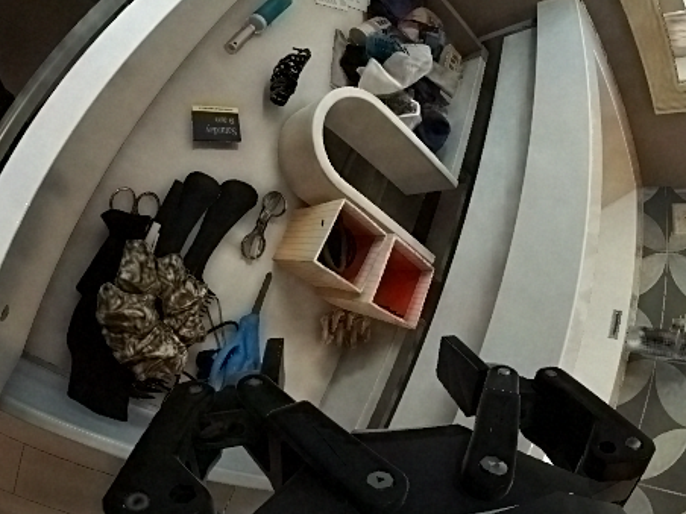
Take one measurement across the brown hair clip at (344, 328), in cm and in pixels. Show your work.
True span ≈ 5.4 cm
Opposite edges: (322, 326), (370, 332)
Apparent span = √((370 − 322)² + (332 − 326)²) = 48 px
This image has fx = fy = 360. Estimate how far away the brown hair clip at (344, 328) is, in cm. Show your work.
Depth = focal length × true span / apparent span = 360 × 5.4 / 48 = 40.5 cm
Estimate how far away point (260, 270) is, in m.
0.365
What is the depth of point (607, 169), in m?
0.461
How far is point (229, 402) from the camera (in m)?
0.107
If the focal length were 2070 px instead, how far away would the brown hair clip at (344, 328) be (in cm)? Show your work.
Depth = focal length × true span / apparent span = 2070 × 5.4 / 48 = 232.9 cm
